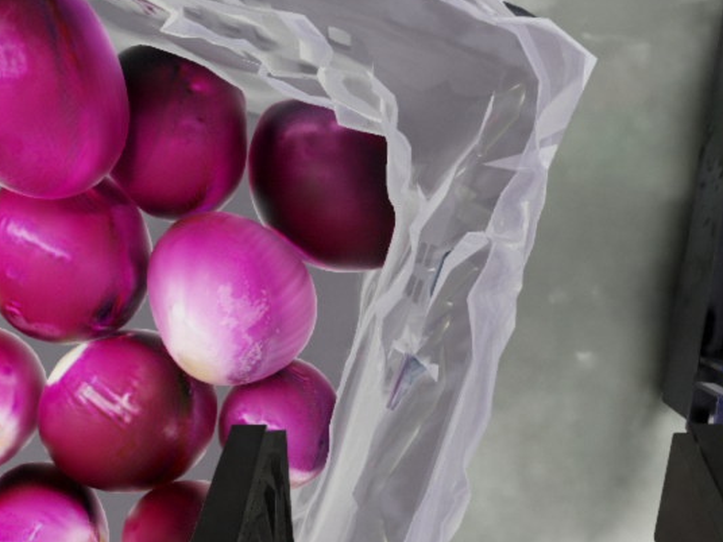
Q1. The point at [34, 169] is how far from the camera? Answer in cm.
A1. Close to 33.0 cm.

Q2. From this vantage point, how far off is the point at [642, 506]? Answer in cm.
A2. I'd estimate 47.2 cm.

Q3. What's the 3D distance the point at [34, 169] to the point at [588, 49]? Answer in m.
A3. Around 0.292 m, point to point.

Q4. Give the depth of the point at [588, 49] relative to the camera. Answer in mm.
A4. The point at [588, 49] sits about 455 mm away.

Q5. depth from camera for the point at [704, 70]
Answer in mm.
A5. Somewhere near 455 mm.

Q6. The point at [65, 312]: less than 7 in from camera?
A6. No.

